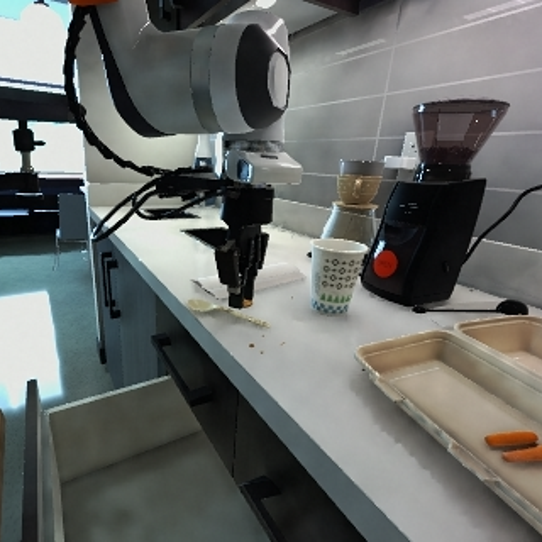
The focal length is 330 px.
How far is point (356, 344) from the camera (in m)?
0.458
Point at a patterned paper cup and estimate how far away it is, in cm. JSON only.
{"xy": [336, 266], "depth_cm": 50.1}
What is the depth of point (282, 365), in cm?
40.4
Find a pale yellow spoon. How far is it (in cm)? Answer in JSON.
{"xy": [195, 305], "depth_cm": 54.7}
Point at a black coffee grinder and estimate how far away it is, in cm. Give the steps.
Pixel: (444, 190)
Edges: (399, 304), (449, 164)
Apparent span = sqrt((449 - 399)**2 + (304 - 164)**2) = 149 px
Physical span ~ 24.7 cm
Distance from the camera = focal length * physical span / apparent span = 330 * 24.7 / 149 = 54.7 cm
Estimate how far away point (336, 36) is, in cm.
93.7
